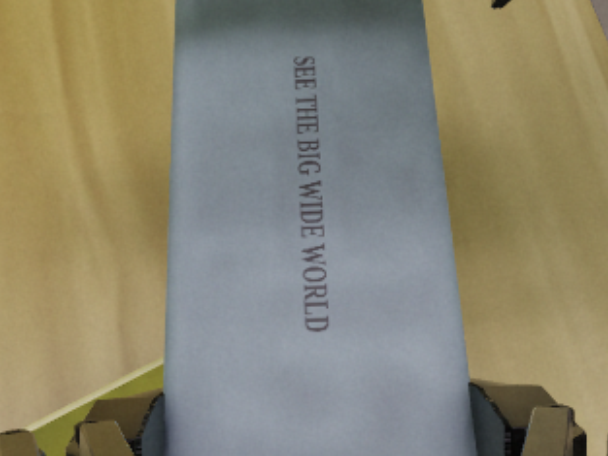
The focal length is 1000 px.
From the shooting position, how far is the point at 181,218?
0.764ft

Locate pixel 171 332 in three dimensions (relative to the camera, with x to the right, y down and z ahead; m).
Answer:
(-0.029, 0.023, 0.219)

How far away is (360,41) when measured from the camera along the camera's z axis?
0.847ft

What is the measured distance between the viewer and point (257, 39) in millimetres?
259

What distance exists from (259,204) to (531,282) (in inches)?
7.43

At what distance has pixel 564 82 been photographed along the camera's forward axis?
43.1 centimetres

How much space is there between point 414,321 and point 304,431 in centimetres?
3.5

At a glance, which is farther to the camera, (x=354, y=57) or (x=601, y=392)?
(x=601, y=392)

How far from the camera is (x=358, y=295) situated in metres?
0.222

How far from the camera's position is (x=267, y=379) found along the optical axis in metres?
0.213

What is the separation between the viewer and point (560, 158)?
416 mm

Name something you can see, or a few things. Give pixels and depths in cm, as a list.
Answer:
- blue glasses case [327, 94]: 25.0 cm

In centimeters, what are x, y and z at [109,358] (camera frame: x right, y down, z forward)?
(-7.0, 4.7, 35.8)

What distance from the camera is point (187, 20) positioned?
26.3 cm

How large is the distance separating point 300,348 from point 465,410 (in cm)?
3.7

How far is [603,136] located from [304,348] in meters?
0.250

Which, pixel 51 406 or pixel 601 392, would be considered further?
pixel 601 392

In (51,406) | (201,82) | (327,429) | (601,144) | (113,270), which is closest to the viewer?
(327,429)
